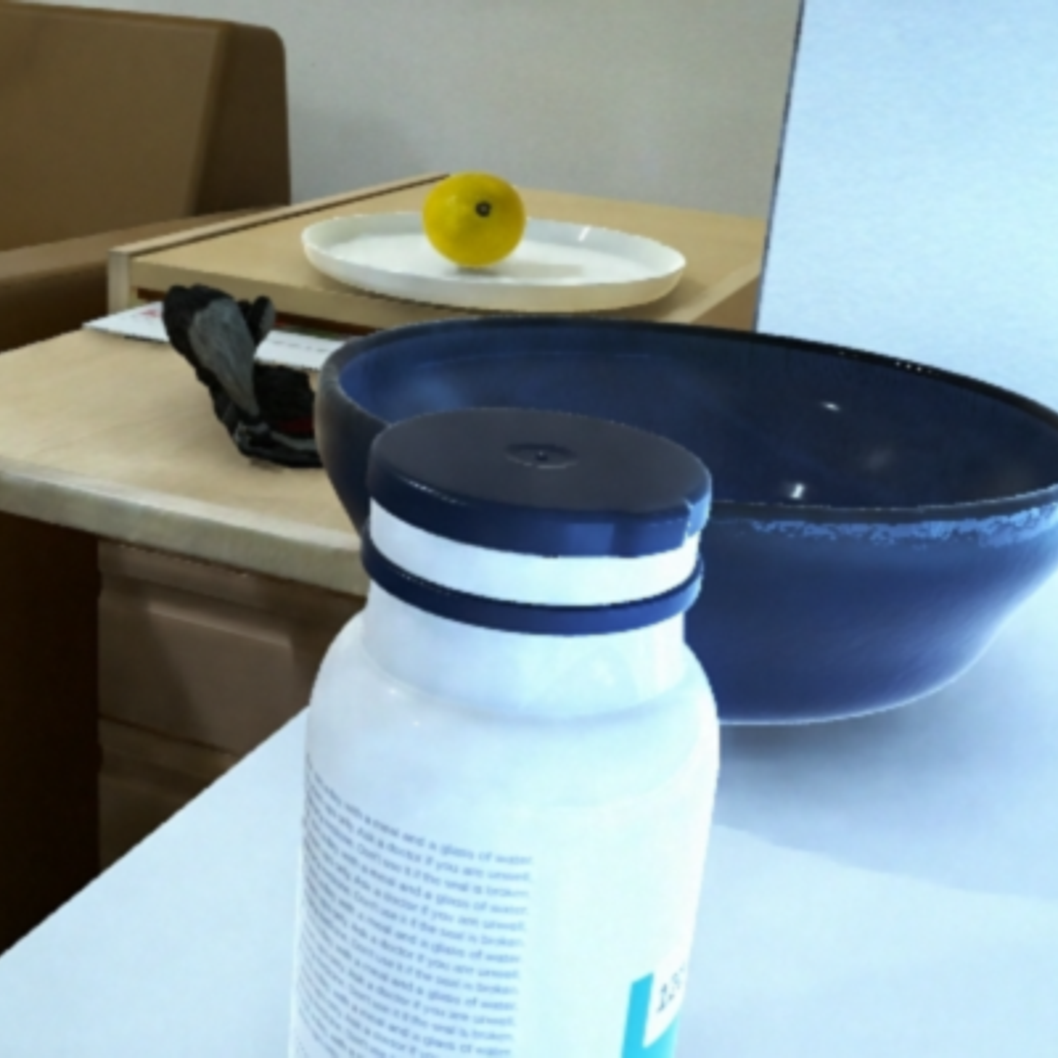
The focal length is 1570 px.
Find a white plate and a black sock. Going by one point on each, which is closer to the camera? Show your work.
White plate: pixel (368, 242), depth: about 113.8 cm
Black sock: pixel (223, 331), depth: about 76.0 cm
Depths: 76.0 < 113.8
Closer to the camera: black sock
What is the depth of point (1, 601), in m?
1.16
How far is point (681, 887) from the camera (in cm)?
18.2
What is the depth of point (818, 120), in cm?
64.1
